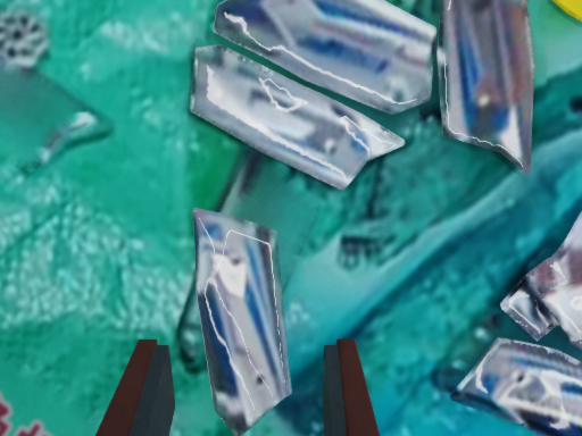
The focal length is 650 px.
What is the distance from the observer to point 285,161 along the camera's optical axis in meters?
0.178

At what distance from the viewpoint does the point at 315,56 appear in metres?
0.178

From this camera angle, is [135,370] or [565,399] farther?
[565,399]

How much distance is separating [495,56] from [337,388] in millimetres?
102

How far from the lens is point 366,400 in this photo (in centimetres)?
13.3

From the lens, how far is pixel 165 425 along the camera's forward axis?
14.7 cm

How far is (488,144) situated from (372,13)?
0.158 feet

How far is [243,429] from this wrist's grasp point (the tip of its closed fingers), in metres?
0.024

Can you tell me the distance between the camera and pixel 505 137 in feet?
0.584

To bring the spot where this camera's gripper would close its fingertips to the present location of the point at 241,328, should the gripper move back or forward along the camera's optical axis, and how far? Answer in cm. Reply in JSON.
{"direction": "forward", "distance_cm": 1.9}

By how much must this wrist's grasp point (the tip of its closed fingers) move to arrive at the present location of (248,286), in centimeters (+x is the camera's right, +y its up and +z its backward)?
(-0.1, 2.0, -1.9)

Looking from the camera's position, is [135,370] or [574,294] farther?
[574,294]

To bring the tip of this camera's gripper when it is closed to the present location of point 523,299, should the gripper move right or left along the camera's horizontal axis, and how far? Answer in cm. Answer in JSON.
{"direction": "right", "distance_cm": 7.4}

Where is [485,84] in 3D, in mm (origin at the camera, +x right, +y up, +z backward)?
(54, 37, -179)

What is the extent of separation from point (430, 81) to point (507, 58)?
0.90 inches

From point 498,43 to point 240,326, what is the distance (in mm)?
105

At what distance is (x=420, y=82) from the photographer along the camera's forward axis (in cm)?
17.6

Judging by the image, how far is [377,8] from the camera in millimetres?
178

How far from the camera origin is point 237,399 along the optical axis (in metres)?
0.172

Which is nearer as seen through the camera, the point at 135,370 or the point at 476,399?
the point at 135,370

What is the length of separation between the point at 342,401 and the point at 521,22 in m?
0.117

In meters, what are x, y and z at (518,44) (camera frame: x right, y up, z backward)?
(0.063, 0.048, -0.180)

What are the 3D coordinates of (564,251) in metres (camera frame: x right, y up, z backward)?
(0.074, -0.009, -0.175)

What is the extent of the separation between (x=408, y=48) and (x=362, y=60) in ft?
0.043

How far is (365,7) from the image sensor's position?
0.178 meters
